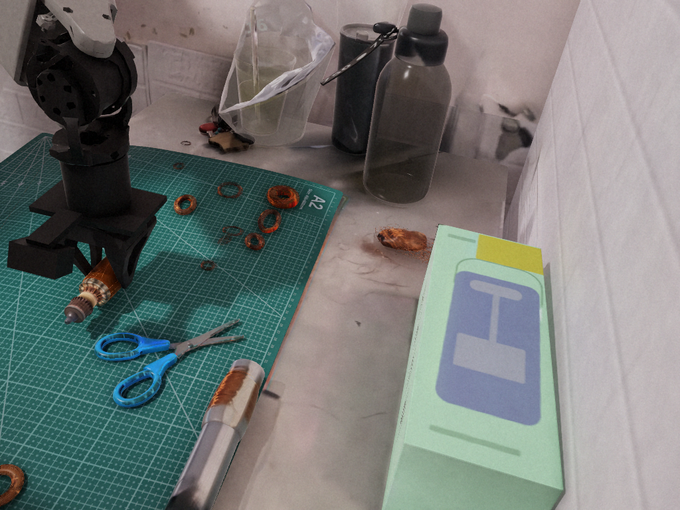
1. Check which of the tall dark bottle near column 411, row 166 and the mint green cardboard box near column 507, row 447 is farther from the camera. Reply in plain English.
The more distant is the tall dark bottle.
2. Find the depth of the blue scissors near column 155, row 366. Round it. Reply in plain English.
The camera is 53 cm from the blue scissors near column 155, row 366.
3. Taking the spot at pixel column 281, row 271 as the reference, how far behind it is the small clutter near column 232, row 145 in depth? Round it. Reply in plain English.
23 cm, approximately.
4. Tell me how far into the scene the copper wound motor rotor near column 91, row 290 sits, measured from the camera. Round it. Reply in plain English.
Close to 56 cm.
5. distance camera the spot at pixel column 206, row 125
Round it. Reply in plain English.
The spot at pixel column 206, row 125 sits about 94 cm away.
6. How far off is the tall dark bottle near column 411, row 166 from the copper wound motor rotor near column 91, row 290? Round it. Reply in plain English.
Around 44 cm, point to point.
